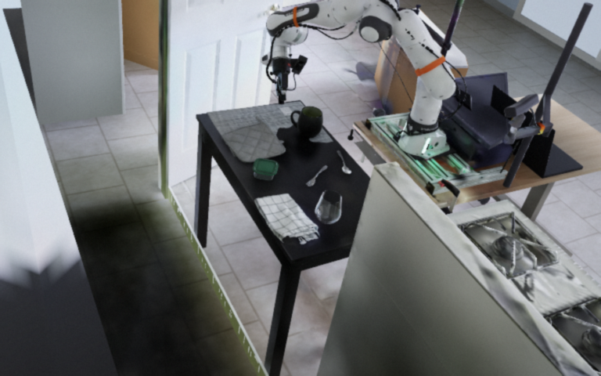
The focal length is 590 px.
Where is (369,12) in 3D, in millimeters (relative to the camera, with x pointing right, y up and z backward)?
(248, 626, -2127)

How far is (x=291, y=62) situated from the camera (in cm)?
245.1

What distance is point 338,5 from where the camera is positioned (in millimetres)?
2172

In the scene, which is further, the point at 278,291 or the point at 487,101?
the point at 487,101

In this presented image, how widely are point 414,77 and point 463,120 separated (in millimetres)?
1376

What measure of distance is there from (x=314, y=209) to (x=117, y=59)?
77.43 inches

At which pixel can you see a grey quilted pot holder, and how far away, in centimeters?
(241, 140), 237.5 centimeters

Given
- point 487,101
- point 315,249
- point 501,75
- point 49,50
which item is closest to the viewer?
point 315,249

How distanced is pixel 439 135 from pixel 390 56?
1877mm

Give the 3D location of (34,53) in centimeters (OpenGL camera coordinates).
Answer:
(-146.1, 73.6, -326.0)

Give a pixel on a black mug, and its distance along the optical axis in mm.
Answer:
(311, 114), 2508 mm

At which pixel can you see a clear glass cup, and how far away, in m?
(330, 201), 2.099 m

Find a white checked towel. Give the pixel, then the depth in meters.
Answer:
(283, 212), 2.070 meters

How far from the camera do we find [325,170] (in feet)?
7.635

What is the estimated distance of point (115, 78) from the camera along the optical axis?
3.576 m

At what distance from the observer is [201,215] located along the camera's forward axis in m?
2.791

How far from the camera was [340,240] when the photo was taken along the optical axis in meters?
2.022

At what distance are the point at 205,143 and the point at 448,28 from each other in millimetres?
1128

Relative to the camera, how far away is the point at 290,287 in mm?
2043

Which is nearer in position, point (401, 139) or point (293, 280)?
point (293, 280)

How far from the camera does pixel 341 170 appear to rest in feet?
7.687
